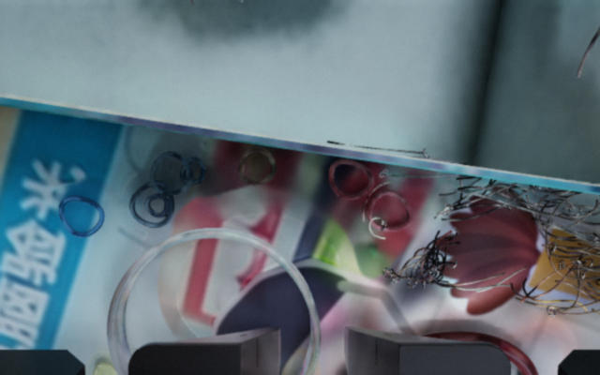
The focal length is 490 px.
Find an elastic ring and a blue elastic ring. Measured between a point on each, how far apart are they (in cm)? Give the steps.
Elastic ring: pixel (243, 177), depth ~ 19.9 cm
Blue elastic ring: pixel (71, 232), depth ~ 20.2 cm
Gap across the image ~ 7.4 cm
Depth gap = 20.2 - 19.9 = 0.3 cm
Total distance = sqrt(gap across the image**2 + depth gap**2) = sqrt(7.4**2 + 0.3**2) = 7.4 cm
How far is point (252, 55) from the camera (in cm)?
19.2
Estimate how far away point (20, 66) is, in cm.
19.3
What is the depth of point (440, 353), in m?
0.12
